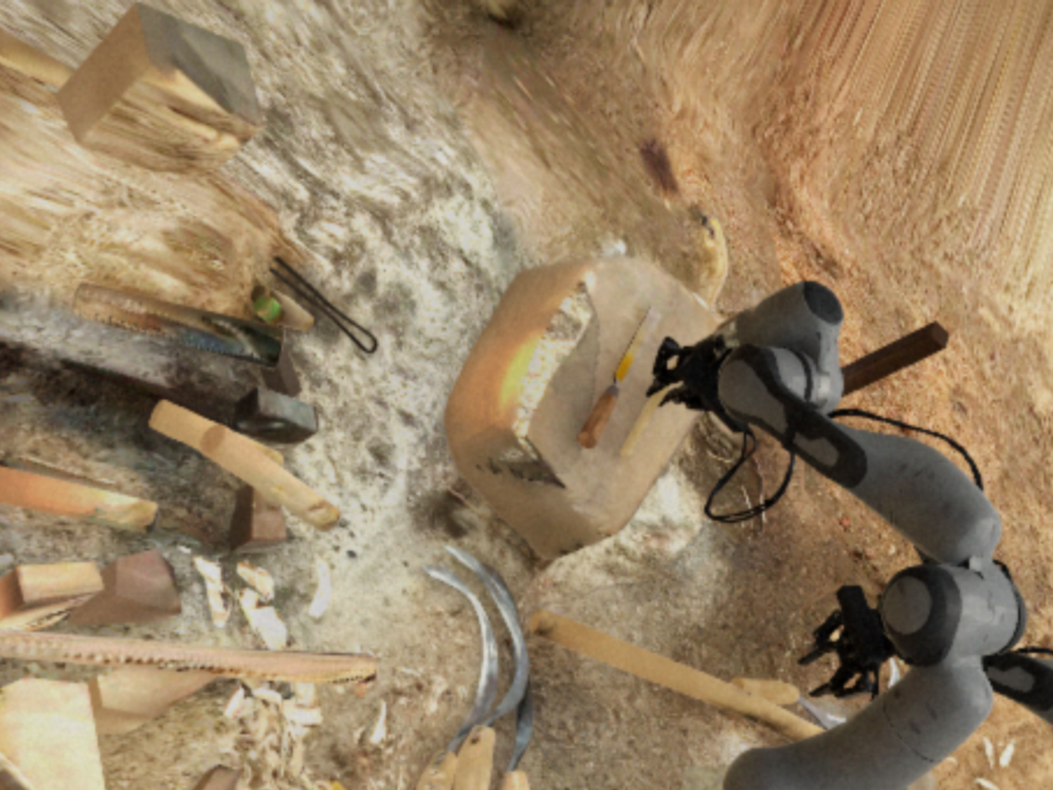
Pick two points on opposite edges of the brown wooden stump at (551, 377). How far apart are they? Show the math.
Physical size ≈ 33.6 cm
Edge pixels: (481, 331), (671, 458)
Size in pixels = √((671 − 481)² + (458 − 331)²) = 229 px
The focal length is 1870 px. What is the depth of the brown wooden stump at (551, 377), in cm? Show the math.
Distance from the camera = focal length × physical size / size in pixels = 1870 × 33.6 / 229 = 274.4 cm
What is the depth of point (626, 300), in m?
2.761
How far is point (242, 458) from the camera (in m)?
2.237
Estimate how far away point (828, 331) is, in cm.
243.9
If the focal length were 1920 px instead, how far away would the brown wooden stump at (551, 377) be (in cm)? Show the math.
Distance from the camera = focal length × physical size / size in pixels = 1920 × 33.6 / 229 = 281.7 cm
